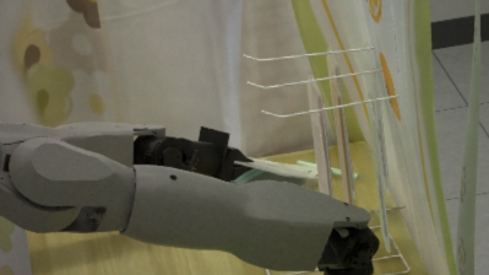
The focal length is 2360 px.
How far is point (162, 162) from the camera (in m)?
3.793
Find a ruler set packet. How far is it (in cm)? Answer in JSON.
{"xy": [380, 199], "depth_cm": 354.1}
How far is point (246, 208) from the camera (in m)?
3.160
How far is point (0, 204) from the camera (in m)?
3.095
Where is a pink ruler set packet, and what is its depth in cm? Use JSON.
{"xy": [327, 181], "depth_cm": 365.4}
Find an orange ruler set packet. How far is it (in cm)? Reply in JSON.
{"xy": [343, 166], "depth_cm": 367.2}
